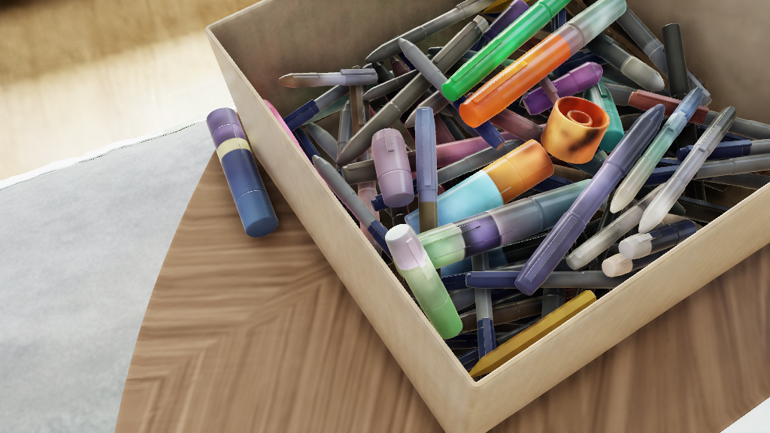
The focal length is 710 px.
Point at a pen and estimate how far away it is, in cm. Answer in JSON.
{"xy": [664, 143], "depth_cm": 32.1}
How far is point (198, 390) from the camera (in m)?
0.34
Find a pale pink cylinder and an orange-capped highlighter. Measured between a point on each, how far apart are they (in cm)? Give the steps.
Pale pink cylinder: pixel (385, 140), depth ≈ 32.8 cm
Orange-capped highlighter: pixel (496, 92), depth ≈ 32.7 cm
Difference across the image ≈ 5.6 cm
Depth difference = 32.8 - 32.7 = 0.1 cm
Straight-line distance = √(difference across the image² + depth difference²) = √(5.6² + 0.1²) = 5.6 cm
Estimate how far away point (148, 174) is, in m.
1.00
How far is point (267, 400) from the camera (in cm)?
33.8
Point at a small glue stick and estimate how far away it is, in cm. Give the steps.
Position in the image: (263, 221)
Edge pixels: (226, 177), (257, 166)
Apparent size = √((257 - 226)² + (177 - 166)²) = 33 px
Actual size ≈ 1.8 cm
Distance = focal length · actual size / apparent size = 710 · 1.8 / 33 = 38.7 cm
